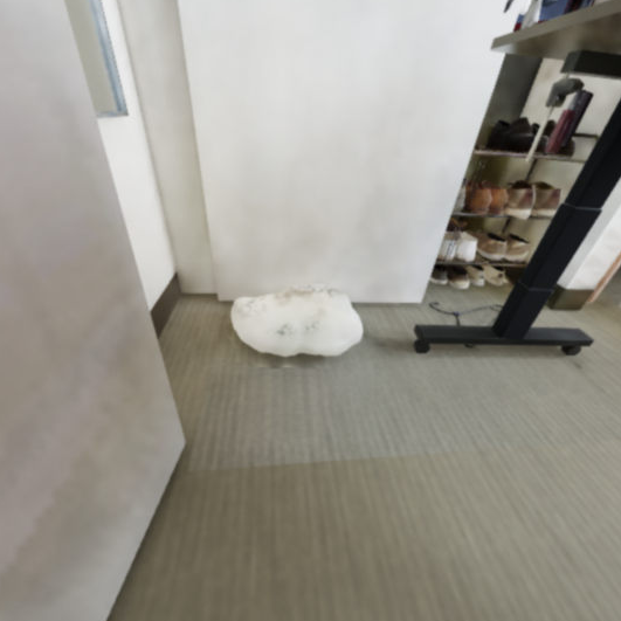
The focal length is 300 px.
In this image, the depth of the surface at [482, 506] is roughly 21.7 in.
The estimated depth of the surface at [499, 111] from the camera is 58.0 in.
In this photo, of the surface at [508, 580] and the white plastic bag located at [329, 333], the more distant one is the white plastic bag located at [329, 333].
Depth comparison of the shoe rack located at [504, 153] and the surface at [587, 421]: the farther is the shoe rack located at [504, 153].
The photo places the surface at [441, 41] at a depth of 30.4 in.
Of the surface at [601, 580] and the surface at [219, 170], the one in front from the camera's view is the surface at [601, 580].
